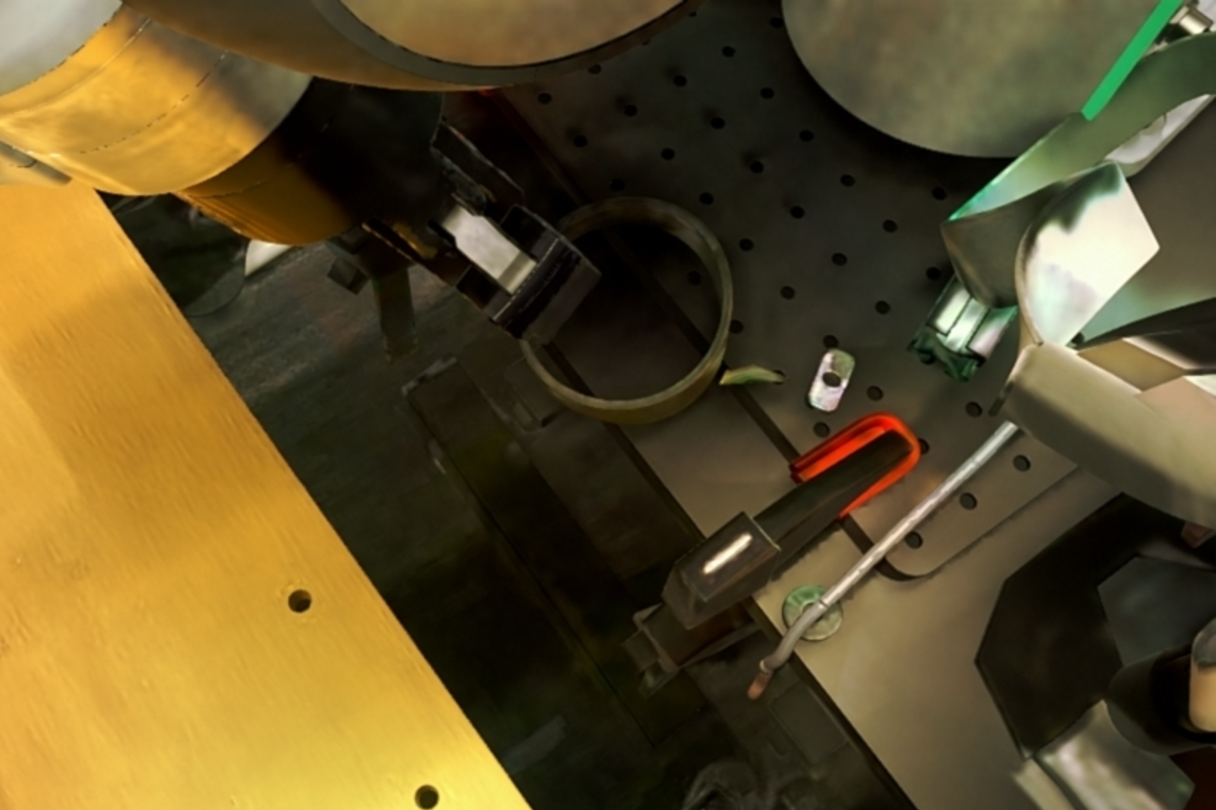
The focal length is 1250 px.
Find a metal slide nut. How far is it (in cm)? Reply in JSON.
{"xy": [838, 367], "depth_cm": 46.4}
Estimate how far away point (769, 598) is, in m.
0.452
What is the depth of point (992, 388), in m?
0.465
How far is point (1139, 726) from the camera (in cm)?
41.2
